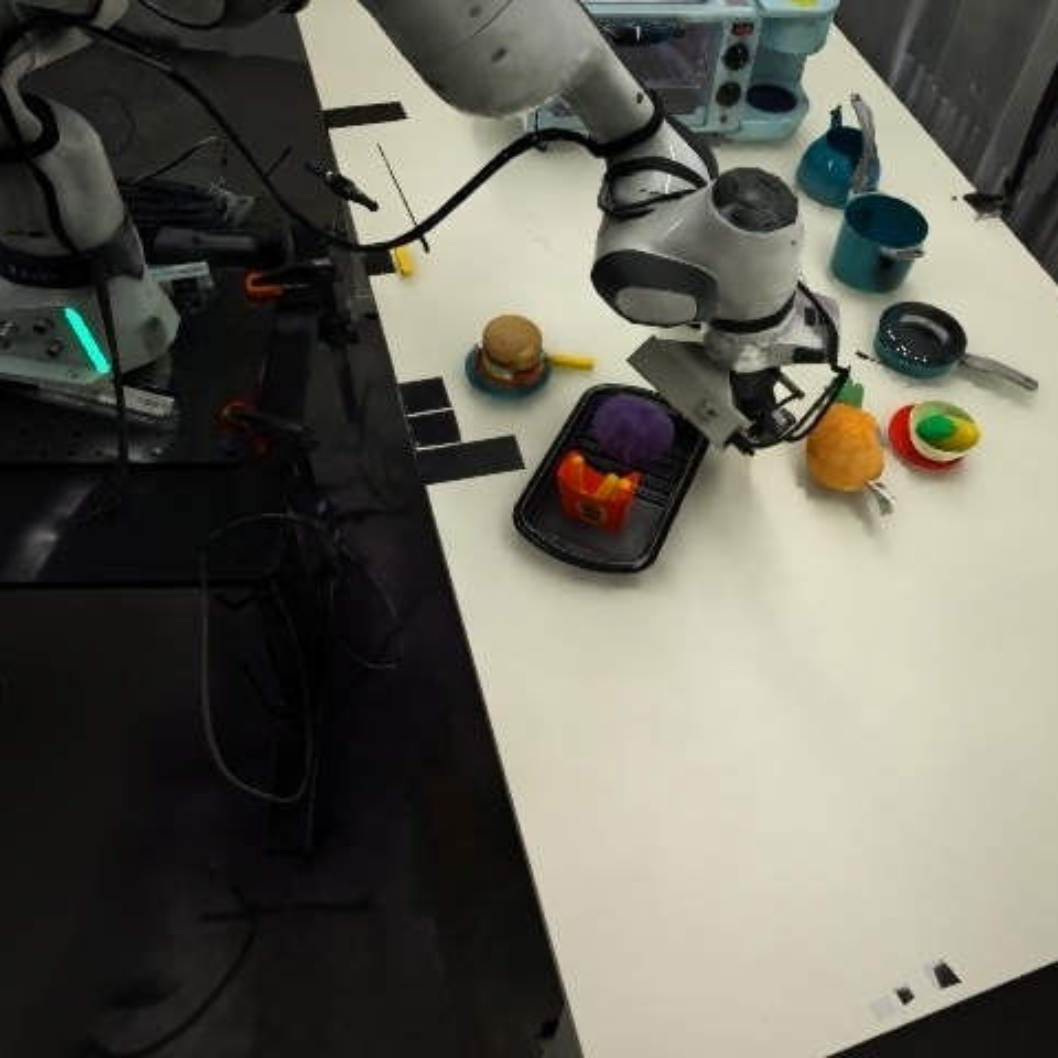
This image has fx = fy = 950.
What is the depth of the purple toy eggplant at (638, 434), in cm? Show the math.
Real size ≈ 8.3 cm
Edges: (605, 401), (660, 456)
Apparent size = √((660 − 605)² + (456 − 401)²) = 78 px
Depth = focal length × real size ÷ apparent size = 950 × 8.3 ÷ 78 = 101.1 cm
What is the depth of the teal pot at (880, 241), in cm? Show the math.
Real size ≈ 13.7 cm
Edges: (866, 293), (894, 196)
Apparent size = √((894 − 866)² + (293 − 196)²) = 101 px
Depth = focal length × real size ÷ apparent size = 950 × 13.7 ÷ 101 = 128.9 cm
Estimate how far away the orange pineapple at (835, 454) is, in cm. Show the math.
Real size ≈ 8.4 cm
Edges: (808, 464), (883, 439)
Apparent size = √((883 − 808)² + (464 − 439)²) = 79 px
Depth = focal length × real size ÷ apparent size = 950 × 8.4 ÷ 79 = 101.0 cm
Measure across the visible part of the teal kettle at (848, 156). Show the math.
Real size ≈ 13.0 cm
Edges: (817, 204), (872, 122)
Apparent size = √((872 − 817)² + (204 − 122)²) = 99 px
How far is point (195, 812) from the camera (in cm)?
152.5
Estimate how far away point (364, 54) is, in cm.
146.3
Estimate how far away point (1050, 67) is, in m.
1.492
